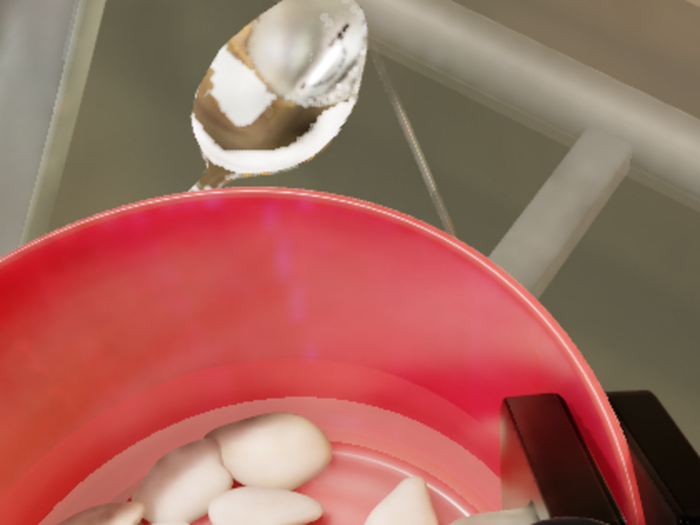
What's the distance from my viewpoint to point (510, 417)? (in centimetres) A rough figure will do. Answer in a sentence.
The camera is 16 cm from point (510, 417).
What's the distance from my viewpoint to point (340, 255)? (in centimetres) A rough figure will do. Answer in a sentence.
The camera is 19 cm from point (340, 255).
What's the distance from my viewpoint to the silver spoon at pixel (285, 69)? (in centimetres) A rough figure will do. Answer in a sentence.
The camera is 39 cm from the silver spoon at pixel (285, 69).
What's the distance from my viewpoint to point (690, 477)? (in centimetres) A rough figure will do. Answer in a sentence.
The camera is 14 cm from point (690, 477).
What's the distance from my viewpoint to point (459, 414)? (in centimetres) A rough figure will do. Answer in a sentence.
The camera is 19 cm from point (459, 414).
What's the distance from my viewpoint to point (154, 330)? (in centimetres) A rough figure will do. Answer in a sentence.
The camera is 20 cm from point (154, 330).
I'd like the distance from the camera to point (357, 447). (in centimetres) A rough figure will do. Tell me briefly.
Roughly 21 cm from the viewpoint.
So how far away from us is point (210, 475) in this picture? (in centimetres) A rough figure will do. Tell me briefly.
Estimated at 21 cm.
